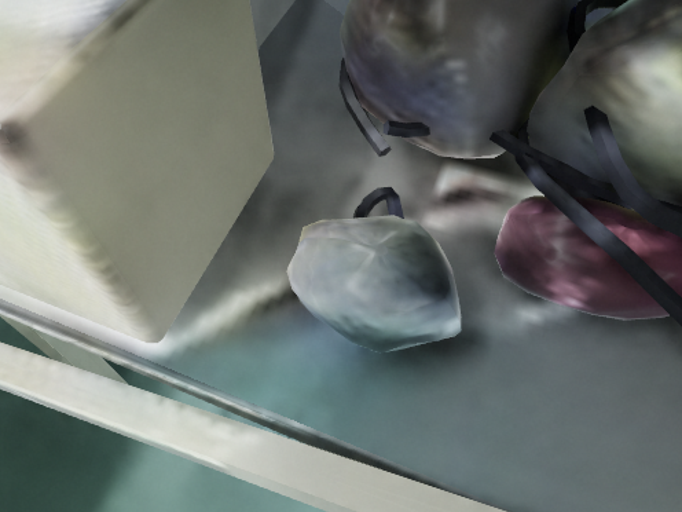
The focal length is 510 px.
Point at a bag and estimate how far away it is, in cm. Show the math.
Location: (378, 264)
Edges: (298, 297), (450, 266)
Size in pixels = sqrt((450 - 298)^2 + (297 - 266)^2) = 155 px
True size: about 5.9 cm
Depth = focal length * true size / size in pixels = 510 * 5.9 / 155 = 19.4 cm
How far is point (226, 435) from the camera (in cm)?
19.7
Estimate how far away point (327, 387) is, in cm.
21.2
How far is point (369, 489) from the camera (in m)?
0.185
